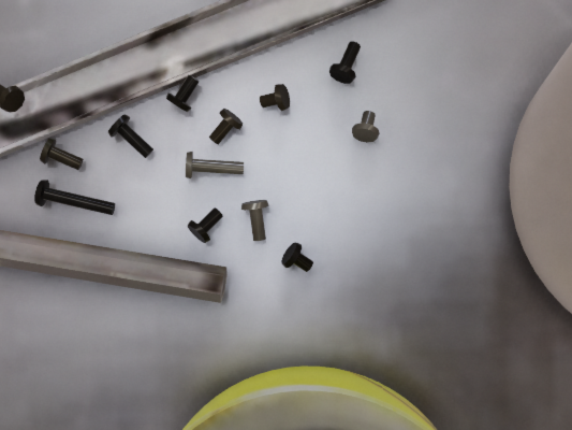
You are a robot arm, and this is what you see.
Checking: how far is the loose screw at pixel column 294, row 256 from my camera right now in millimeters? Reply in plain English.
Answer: The depth at the loose screw at pixel column 294, row 256 is 110 mm.
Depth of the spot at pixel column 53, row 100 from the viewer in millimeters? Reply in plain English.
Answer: Seen from the camera, the spot at pixel column 53, row 100 lies at a depth of 116 mm.
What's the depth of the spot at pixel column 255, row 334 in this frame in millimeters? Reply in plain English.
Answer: Measured from the camera, the spot at pixel column 255, row 334 is 113 mm away.
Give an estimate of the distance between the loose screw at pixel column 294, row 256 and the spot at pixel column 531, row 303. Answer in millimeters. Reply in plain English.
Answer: Going straight from the loose screw at pixel column 294, row 256 to the spot at pixel column 531, row 303 covers 37 mm.
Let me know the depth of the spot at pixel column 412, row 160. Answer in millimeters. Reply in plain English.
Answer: Along the camera's viewing axis, the spot at pixel column 412, row 160 is 115 mm out.
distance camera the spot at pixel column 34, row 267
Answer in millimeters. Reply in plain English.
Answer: From the lens, the spot at pixel column 34, row 267 is about 111 mm away.
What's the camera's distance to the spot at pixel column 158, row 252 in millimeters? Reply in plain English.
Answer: Seen from the camera, the spot at pixel column 158, row 252 lies at a depth of 115 mm.
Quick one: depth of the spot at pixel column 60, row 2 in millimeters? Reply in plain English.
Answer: The spot at pixel column 60, row 2 lies at roughly 119 mm from the camera.
